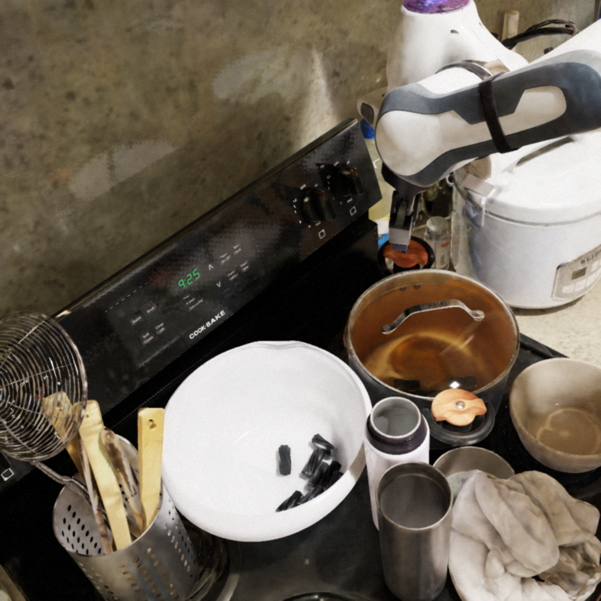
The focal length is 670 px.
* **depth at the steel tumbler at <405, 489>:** 75.4 centimetres
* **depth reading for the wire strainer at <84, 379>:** 68.8 centimetres
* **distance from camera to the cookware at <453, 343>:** 86.5 centimetres
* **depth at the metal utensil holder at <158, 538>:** 71.7 centimetres
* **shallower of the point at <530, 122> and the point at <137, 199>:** the point at <530, 122>
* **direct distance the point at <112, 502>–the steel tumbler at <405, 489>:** 32.5 centimetres
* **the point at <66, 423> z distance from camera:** 72.8 centimetres
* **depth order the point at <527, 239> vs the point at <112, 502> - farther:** the point at <527, 239>
